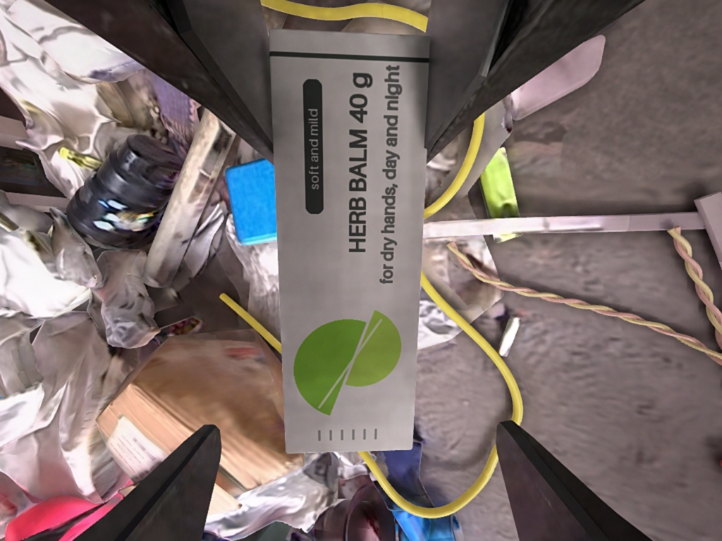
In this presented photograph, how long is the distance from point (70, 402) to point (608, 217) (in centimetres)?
48.9

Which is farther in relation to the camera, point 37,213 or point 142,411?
point 37,213

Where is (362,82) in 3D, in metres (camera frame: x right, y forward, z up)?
(0.001, 0.075, 0.054)

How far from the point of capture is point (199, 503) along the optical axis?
0.232 ft

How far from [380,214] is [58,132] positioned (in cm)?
40.9

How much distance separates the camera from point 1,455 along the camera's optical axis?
247mm

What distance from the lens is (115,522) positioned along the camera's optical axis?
2.07 inches

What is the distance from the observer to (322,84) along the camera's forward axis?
74 millimetres

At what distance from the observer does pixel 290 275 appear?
0.083m

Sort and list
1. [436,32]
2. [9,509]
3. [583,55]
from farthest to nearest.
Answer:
[9,509] > [583,55] > [436,32]

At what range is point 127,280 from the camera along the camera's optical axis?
0.269 meters

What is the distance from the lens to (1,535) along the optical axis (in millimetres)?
241

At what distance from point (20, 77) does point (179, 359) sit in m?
0.297

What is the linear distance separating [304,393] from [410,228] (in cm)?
6.6

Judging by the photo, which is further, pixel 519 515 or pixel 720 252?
pixel 720 252

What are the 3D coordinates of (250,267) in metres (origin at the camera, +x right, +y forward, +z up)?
(-0.122, 0.289, 0.004)

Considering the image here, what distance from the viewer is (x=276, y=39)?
0.236 feet
